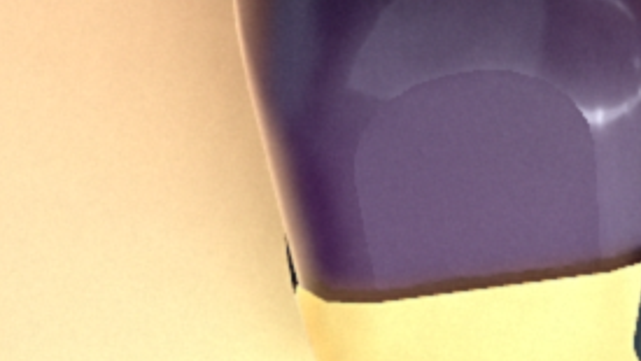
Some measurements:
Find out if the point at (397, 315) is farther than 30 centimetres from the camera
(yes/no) No.
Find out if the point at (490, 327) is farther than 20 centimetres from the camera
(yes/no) No.
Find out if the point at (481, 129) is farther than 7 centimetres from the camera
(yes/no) Yes.
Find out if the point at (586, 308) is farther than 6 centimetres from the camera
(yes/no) Yes.
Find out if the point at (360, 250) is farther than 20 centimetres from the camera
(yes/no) No.
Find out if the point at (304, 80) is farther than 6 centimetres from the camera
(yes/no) Yes.
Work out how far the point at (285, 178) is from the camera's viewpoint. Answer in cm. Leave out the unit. 10.9
